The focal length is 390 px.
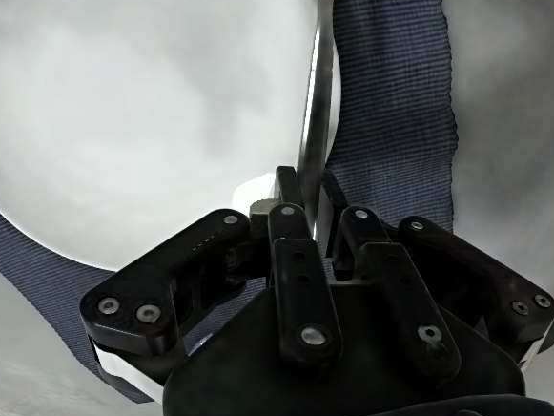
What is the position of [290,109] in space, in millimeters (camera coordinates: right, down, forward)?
(7, -47, 179)

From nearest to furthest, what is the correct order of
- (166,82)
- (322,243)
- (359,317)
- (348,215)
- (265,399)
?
(265,399) < (359,317) < (348,215) < (322,243) < (166,82)

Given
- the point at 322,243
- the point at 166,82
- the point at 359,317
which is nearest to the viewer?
the point at 359,317

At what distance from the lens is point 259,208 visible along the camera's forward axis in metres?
0.135

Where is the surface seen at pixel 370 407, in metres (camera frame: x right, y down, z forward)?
(0.018, 0.037, 0.065)

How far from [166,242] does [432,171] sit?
177 millimetres

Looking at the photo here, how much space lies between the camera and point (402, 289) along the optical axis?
0.086 meters

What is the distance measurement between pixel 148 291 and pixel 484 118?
8.43 inches

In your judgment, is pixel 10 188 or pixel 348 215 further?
pixel 10 188

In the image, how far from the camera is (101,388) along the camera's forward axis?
35.0cm

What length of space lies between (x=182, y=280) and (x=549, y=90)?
0.245 m

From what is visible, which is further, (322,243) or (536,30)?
(536,30)

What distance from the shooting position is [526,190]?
0.808 ft

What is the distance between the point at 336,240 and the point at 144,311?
0.077 m

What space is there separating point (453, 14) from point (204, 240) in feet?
0.563

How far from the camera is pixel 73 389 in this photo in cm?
35.1

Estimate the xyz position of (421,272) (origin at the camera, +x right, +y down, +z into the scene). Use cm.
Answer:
(5.3, 2.3, 13.2)

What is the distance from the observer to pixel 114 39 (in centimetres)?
15.5

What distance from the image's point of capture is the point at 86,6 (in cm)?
14.2

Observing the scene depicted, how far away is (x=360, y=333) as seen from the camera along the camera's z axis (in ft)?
0.269

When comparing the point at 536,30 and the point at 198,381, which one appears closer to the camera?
the point at 198,381

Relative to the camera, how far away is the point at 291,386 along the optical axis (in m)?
0.068

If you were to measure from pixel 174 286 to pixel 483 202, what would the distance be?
0.234m
